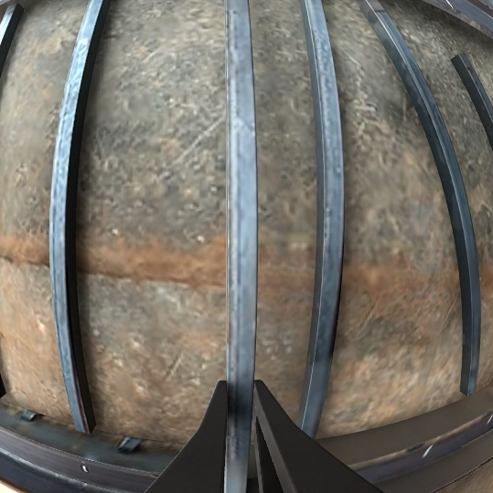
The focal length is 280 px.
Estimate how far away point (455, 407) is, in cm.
12.9
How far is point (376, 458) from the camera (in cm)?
10.8
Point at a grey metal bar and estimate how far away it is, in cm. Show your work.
Location: (238, 177)
Endpoints: (226, 230), (257, 230)
Apparent size = 257 - 226 = 31 px
Real size ~ 1.1 cm
Distance from the camera = focal length * real size / apparent size = 280 * 1.1 / 31 = 9.9 cm
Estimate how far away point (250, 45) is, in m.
0.097
